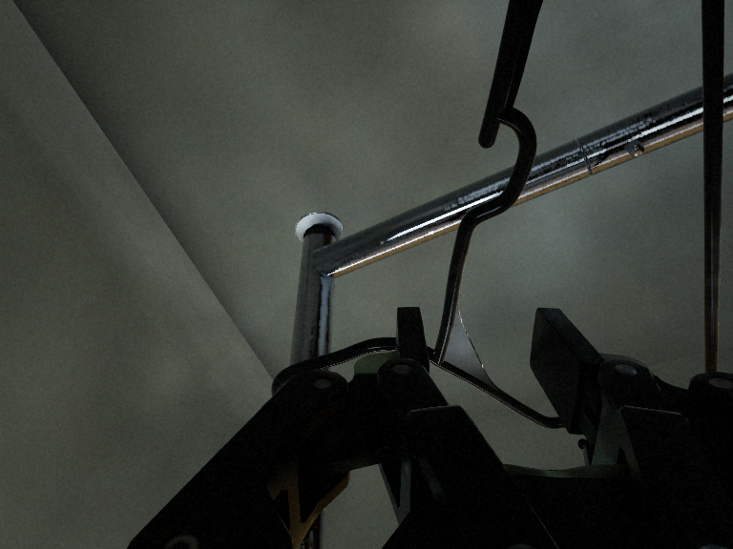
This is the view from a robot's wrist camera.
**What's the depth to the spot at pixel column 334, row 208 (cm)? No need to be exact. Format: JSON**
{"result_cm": 167}

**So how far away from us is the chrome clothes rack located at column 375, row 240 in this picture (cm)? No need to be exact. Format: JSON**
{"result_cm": 35}

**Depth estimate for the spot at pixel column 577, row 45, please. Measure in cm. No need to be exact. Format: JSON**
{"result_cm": 136}

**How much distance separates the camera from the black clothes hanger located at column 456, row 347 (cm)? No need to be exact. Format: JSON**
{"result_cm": 27}

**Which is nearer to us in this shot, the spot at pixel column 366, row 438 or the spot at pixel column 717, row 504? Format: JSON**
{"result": "spot at pixel column 717, row 504"}

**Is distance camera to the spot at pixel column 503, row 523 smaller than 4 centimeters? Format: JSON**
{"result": false}

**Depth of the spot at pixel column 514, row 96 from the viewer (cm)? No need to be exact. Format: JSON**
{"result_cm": 17}

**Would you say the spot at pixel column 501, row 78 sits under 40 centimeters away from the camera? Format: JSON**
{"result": true}

